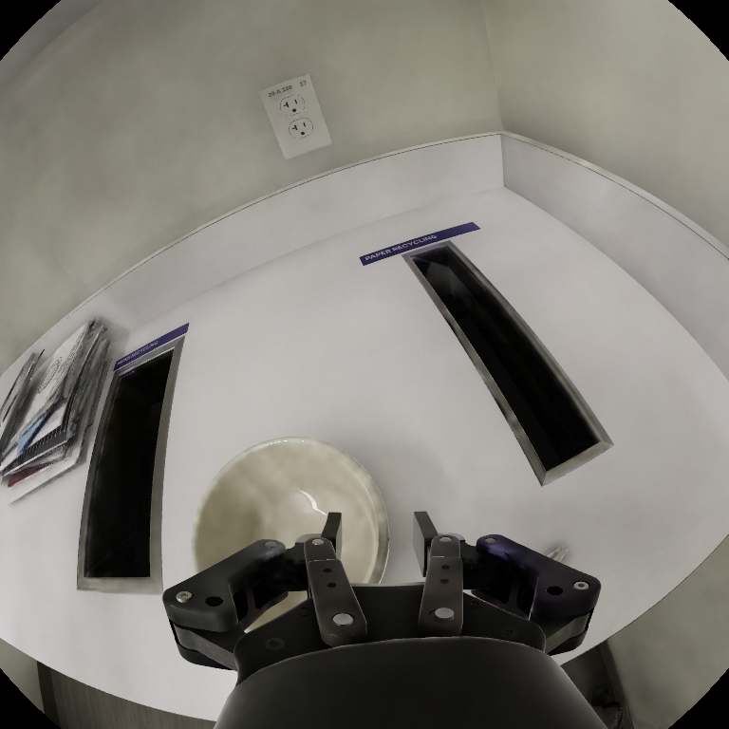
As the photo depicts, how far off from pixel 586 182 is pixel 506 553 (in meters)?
0.420

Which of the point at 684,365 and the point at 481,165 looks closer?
the point at 684,365

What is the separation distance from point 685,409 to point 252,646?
0.337 metres

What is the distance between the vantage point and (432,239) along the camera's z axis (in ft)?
1.367

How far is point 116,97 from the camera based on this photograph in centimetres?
25.1

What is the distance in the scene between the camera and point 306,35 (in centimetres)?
27.6

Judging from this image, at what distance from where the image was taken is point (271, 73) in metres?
0.309

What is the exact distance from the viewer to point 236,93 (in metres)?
0.317

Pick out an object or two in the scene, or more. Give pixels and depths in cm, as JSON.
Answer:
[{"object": "pale magazine", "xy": [37, 396], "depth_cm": 34.9}]

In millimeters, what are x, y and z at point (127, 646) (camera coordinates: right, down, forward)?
(-225, 268, 166)

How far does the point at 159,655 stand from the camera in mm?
163

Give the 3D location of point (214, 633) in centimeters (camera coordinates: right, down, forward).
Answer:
(-4.3, 7.7, 6.4)

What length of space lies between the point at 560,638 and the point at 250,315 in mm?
437

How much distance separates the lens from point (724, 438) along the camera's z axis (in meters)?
0.154

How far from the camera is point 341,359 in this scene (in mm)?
322

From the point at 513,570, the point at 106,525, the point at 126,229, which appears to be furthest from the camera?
the point at 126,229

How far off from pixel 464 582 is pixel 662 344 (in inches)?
11.89

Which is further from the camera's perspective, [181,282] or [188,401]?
[181,282]
